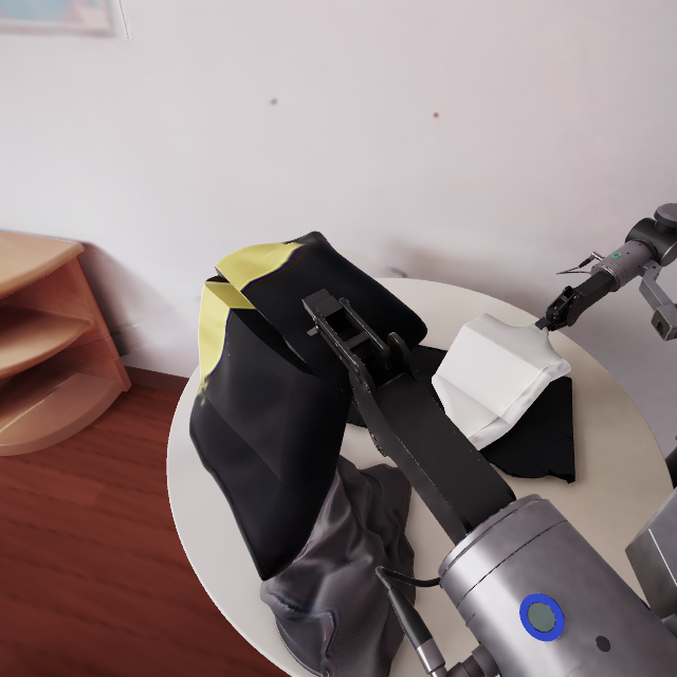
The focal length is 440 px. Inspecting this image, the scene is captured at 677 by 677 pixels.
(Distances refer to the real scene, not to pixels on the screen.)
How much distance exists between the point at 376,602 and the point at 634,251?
686 millimetres

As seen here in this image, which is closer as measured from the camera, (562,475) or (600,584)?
(600,584)

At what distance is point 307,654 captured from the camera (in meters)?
0.482

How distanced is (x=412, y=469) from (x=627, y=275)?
721 mm

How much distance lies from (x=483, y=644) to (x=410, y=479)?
76 millimetres

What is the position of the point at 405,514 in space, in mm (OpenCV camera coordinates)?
(92, 242, 604)

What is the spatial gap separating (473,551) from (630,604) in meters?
0.051

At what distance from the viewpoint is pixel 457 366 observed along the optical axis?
0.757 meters

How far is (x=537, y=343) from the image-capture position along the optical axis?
2.405ft

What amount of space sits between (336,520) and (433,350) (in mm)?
428

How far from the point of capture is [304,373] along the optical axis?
0.250 meters

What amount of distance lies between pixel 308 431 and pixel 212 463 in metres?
0.135

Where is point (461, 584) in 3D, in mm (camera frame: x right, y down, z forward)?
(46, 91, 163)

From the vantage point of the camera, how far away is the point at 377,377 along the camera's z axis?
0.222 metres

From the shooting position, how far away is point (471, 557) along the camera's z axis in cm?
16.1

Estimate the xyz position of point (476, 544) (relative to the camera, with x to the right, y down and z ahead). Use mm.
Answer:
(51, 76, 162)

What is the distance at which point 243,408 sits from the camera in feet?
1.007

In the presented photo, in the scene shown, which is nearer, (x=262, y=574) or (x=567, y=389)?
(x=262, y=574)

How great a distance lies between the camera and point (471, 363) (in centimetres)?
74.1

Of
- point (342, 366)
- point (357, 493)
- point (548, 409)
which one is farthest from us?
point (548, 409)

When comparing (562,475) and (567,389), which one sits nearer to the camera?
(562,475)

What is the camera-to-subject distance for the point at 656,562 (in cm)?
16.0

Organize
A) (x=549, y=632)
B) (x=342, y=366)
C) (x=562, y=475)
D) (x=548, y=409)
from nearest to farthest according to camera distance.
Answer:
(x=549, y=632), (x=342, y=366), (x=562, y=475), (x=548, y=409)
